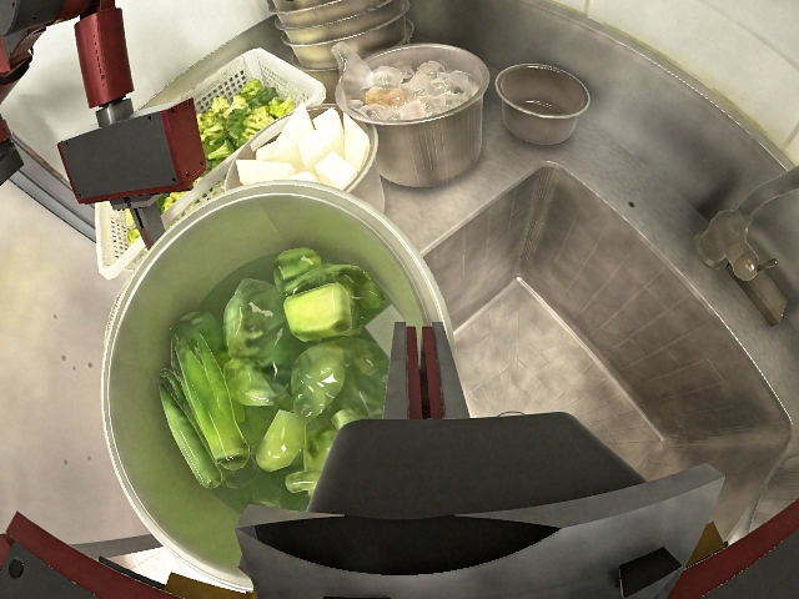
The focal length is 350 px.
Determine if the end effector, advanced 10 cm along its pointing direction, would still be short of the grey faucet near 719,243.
Yes
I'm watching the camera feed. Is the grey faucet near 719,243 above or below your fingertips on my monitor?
Above
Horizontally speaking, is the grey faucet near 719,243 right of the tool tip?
Yes
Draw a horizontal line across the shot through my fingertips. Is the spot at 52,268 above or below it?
Above
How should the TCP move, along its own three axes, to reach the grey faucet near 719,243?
Right: 36.3 cm / down: 1.1 cm / forward: 19.0 cm
